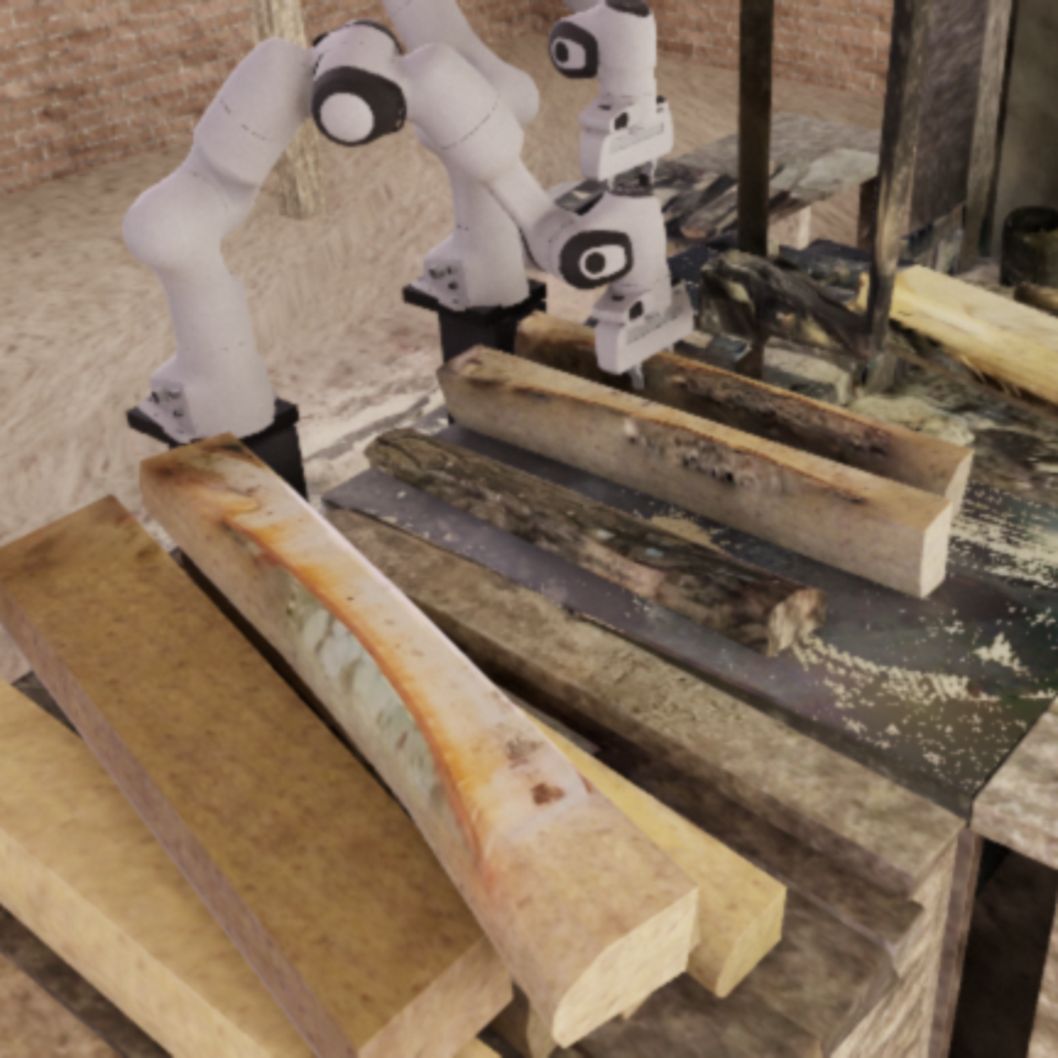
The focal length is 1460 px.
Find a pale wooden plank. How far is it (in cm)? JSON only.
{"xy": [821, 493], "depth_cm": 186.4}
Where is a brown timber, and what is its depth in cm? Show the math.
Pixel: (290, 797)
Endpoints: (163, 847), (325, 727)
Size in the image = √((325 - 163)² + (847 - 727)²) = 202 px
Physical size ≈ 18.0 cm
Distance = focal length · physical size / size in the image = 1460 · 18.0 / 202 = 130.1 cm
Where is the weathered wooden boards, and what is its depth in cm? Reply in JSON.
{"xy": [895, 851], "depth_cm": 152.3}
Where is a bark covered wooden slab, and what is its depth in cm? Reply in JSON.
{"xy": [513, 498], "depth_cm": 197.6}
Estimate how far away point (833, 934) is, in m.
1.52
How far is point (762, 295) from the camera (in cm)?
208.1
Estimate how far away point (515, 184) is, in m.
2.10
